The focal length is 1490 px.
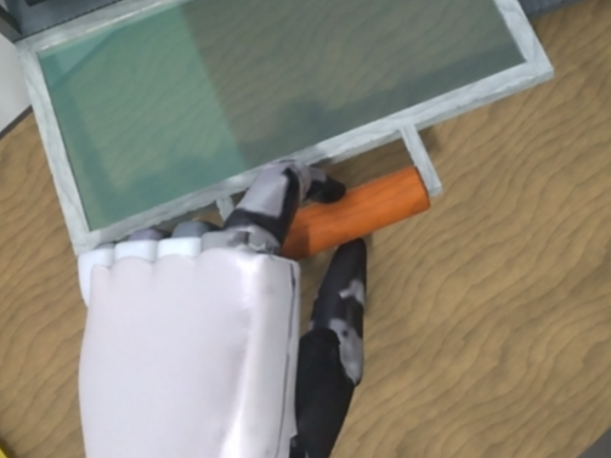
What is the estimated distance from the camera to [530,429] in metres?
0.64

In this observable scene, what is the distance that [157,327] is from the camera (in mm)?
498

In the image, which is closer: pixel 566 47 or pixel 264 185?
pixel 264 185

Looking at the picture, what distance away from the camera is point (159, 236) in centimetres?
51.2

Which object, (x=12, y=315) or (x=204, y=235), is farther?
(x=12, y=315)

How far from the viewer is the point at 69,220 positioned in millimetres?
582

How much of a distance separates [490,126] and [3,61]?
0.22 metres

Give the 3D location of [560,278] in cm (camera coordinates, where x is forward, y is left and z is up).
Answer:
(64.7, -11.1, -2.2)

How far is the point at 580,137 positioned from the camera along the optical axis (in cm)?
65.0

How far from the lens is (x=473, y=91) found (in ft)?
1.89

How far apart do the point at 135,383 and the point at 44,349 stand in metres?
0.16

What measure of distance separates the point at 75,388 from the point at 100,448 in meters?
0.15

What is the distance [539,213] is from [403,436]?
11.4 centimetres

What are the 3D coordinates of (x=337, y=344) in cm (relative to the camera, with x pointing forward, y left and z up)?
(53.7, -1.1, -4.2)

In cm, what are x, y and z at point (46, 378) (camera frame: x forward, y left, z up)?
(65.0, 11.3, -6.5)

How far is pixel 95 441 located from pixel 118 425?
1.3 cm

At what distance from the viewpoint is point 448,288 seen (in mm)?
648

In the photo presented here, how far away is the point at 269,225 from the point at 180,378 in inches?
2.30

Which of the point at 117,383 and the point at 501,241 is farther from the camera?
the point at 501,241

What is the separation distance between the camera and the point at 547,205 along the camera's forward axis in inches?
25.55

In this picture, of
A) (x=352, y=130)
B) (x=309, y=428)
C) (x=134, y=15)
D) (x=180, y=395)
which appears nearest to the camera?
(x=180, y=395)

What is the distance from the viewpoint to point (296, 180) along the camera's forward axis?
0.51m

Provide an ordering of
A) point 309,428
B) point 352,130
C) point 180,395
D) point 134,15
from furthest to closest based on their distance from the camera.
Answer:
point 134,15 → point 352,130 → point 309,428 → point 180,395
